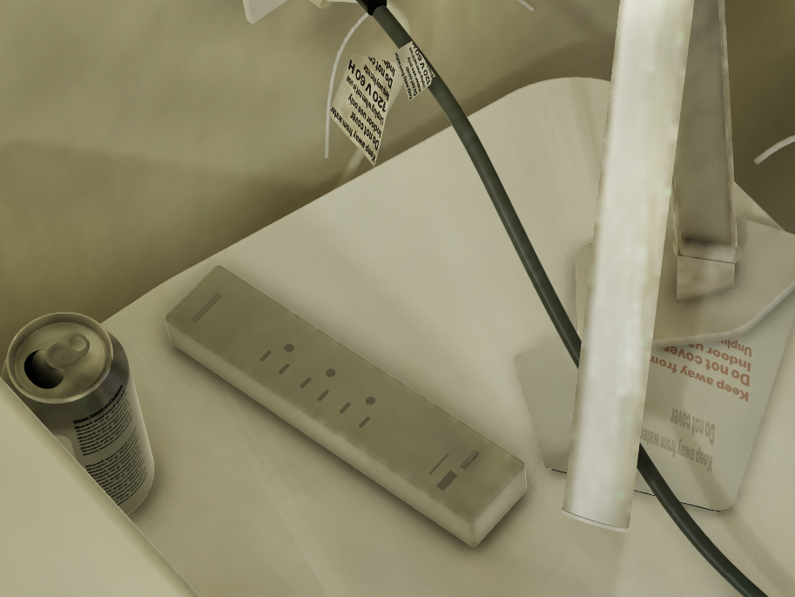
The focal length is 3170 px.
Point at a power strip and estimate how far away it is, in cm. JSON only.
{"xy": [377, 425], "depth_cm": 166.7}
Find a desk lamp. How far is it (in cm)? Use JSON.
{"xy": [669, 120], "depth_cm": 144.0}
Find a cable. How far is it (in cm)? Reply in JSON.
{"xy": [574, 338], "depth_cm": 157.8}
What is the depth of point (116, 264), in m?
1.756
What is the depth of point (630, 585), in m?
1.633
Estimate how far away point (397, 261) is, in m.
1.762
